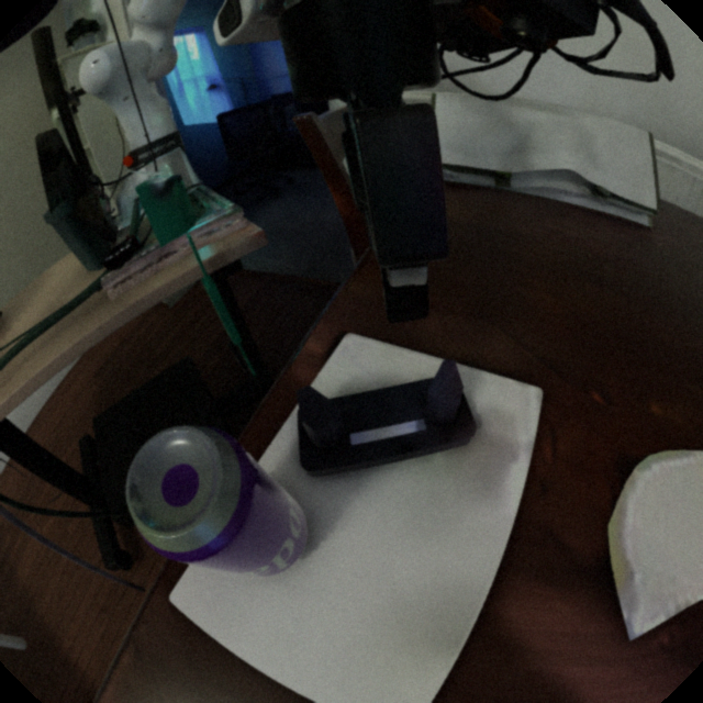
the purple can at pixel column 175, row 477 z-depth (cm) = 12.0
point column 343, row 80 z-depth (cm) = 9.9
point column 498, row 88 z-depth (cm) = 62.9
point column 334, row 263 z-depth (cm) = 177.7
